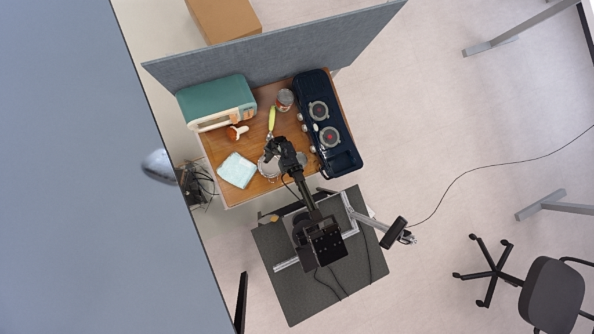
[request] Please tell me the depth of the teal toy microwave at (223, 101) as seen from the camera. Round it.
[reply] 0.7 m
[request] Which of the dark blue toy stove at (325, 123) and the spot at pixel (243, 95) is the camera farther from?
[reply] The dark blue toy stove at (325, 123)
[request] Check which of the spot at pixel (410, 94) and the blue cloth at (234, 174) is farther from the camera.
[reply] The spot at pixel (410, 94)
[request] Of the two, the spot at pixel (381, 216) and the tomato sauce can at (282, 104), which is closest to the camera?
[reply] The tomato sauce can at (282, 104)
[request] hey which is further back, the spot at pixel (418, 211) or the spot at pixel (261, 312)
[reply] The spot at pixel (418, 211)
